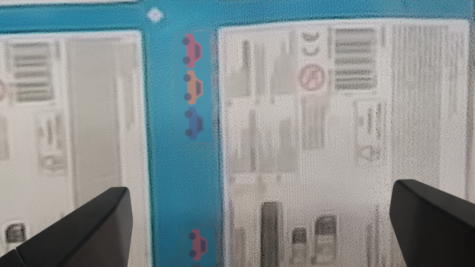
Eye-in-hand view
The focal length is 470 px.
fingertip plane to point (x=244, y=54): 4.0 inches
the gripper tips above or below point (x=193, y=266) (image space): above
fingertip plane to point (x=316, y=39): 4.0 inches
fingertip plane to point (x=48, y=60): 4.1 inches
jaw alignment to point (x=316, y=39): 1.3 inches to the right and 0.8 inches up
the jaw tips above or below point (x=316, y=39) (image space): below
